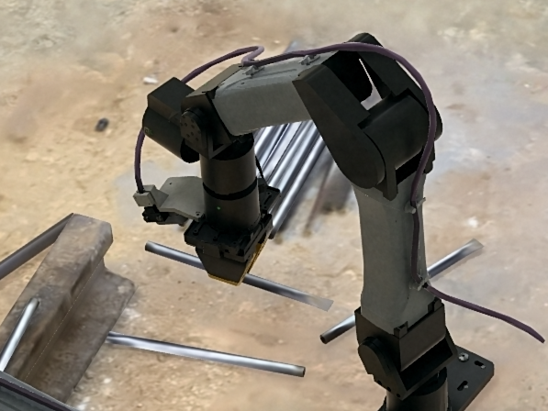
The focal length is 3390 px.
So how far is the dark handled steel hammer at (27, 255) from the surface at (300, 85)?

56 centimetres

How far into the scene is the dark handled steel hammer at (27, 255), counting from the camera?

366 centimetres

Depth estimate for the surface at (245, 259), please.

351 centimetres

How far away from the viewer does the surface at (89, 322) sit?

359 centimetres

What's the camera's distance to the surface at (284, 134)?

378 centimetres

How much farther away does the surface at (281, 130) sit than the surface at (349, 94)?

59 centimetres

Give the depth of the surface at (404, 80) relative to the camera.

323 centimetres

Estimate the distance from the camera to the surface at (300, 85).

321 centimetres

